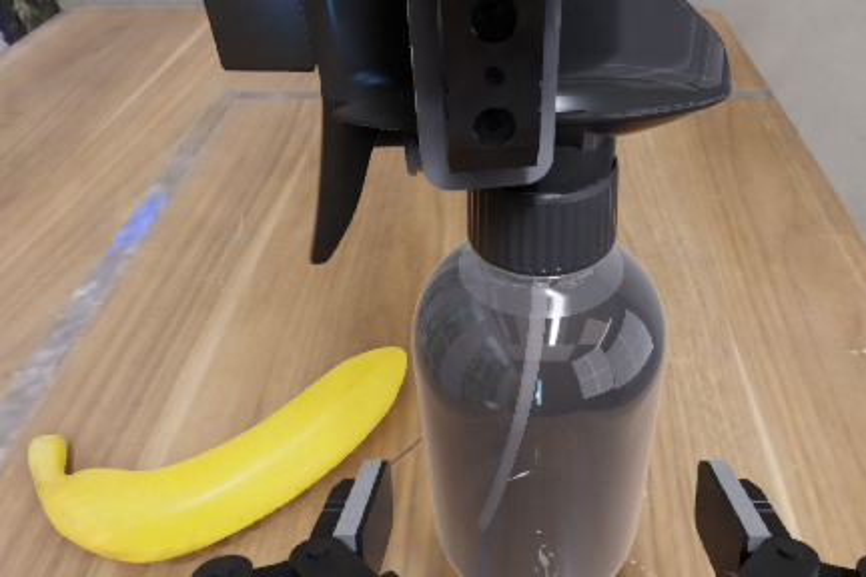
Taken left-right from the claw, pixel (x=391, y=431) is located 7 cm to the left.
Depth-wise, along the approach, the yellow banana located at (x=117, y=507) lies in front of the fingers by 5 cm.
To touch pixel (x=173, y=223), the robot must shift its gripper 24 cm to the left, 3 cm up and 28 cm forward.
The left-right offset of the yellow banana with respect to the end effector is 16 cm to the left.
In the wrist camera image, the vertical offset of the yellow banana from the gripper's pointing line is 4 cm down.
